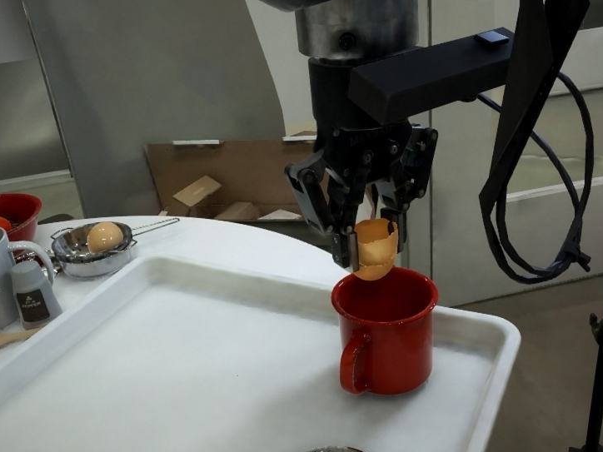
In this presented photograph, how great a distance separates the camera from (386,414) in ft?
1.771

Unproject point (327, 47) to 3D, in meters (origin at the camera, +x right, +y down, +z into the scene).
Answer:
(0.018, -0.120, 0.430)

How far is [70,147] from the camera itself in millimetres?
1152

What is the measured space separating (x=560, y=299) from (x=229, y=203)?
1131 mm

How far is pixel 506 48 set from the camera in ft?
1.377

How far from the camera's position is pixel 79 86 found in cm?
117.2

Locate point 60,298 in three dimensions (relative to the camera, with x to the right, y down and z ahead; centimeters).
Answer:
(-29.0, 8.7, 77.4)

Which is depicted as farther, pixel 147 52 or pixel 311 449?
pixel 147 52

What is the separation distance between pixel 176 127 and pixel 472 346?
895mm

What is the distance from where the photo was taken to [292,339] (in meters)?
0.647

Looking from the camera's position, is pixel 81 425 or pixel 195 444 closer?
pixel 195 444

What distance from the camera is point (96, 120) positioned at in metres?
1.201

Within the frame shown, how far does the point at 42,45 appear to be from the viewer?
43.71 inches

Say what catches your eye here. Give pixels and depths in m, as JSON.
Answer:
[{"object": "metal cookware", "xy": [74, 269], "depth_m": 0.798}, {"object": "round metal container", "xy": [71, 249], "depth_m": 0.848}, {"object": "brown eggshell halves", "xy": [363, 273], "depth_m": 0.531}, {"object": "red mug", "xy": [386, 346], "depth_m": 0.529}, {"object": "small grey shaker", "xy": [42, 303], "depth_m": 0.708}]

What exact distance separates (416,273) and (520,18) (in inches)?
12.14

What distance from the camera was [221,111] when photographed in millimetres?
1376

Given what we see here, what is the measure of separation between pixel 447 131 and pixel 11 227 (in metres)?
1.128

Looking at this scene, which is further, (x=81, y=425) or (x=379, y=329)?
(x=81, y=425)
